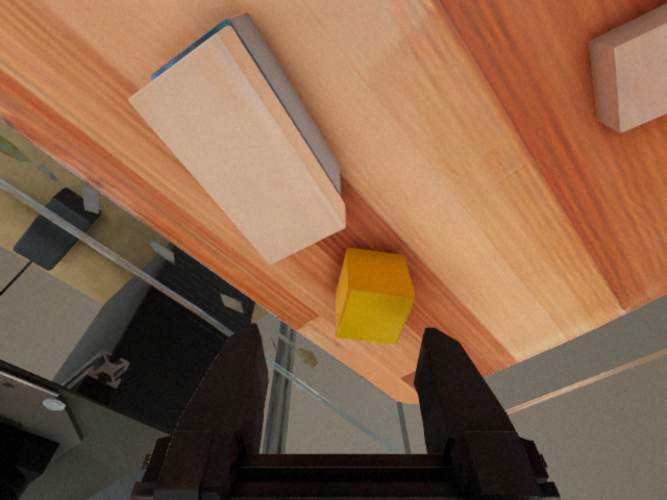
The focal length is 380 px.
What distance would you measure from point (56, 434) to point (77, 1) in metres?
0.210

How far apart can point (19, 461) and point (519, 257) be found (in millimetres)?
270

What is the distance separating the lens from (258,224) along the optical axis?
0.372ft

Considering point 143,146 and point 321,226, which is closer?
point 321,226

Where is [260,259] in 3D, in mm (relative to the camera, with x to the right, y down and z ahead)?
(-35, 5, 177)

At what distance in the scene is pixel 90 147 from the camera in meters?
0.144

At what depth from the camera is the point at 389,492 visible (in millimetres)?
88

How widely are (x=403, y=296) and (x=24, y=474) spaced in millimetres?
219

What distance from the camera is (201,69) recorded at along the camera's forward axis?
3.47 inches

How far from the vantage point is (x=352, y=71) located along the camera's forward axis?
12.9 centimetres

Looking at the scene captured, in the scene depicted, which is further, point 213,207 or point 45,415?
point 45,415

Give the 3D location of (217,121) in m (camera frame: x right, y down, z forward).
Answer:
(-0.029, -0.033, 0.095)

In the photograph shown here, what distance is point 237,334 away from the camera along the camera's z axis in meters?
0.118

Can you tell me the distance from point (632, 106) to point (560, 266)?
8.0 cm

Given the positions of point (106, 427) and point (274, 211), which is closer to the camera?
point (274, 211)

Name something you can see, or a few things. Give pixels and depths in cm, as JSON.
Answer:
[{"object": "yellow block", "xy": [386, 282], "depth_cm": 15.6}, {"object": "light wooden block", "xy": [250, 182], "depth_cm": 10.5}, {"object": "rectangular building block", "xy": [312, 139], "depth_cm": 12.3}]

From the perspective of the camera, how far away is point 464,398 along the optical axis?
0.330ft

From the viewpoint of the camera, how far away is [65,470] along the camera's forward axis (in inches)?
9.26
